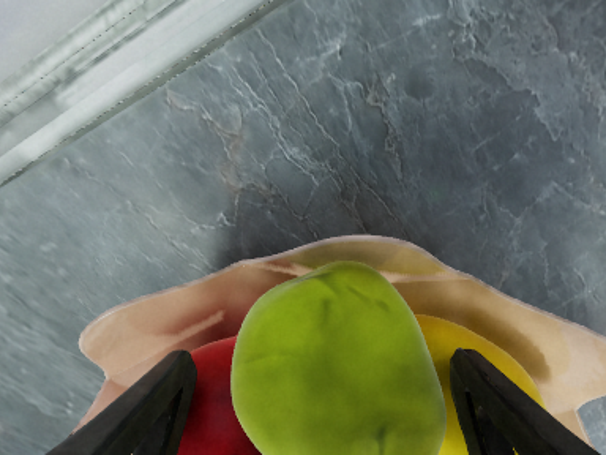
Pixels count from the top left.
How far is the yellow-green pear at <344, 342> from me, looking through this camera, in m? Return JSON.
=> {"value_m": 0.067}
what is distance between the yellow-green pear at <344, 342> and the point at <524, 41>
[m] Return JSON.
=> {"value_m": 0.152}
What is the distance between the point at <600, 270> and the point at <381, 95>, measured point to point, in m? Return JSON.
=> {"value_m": 0.160}
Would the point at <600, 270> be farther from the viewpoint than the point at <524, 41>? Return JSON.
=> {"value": true}
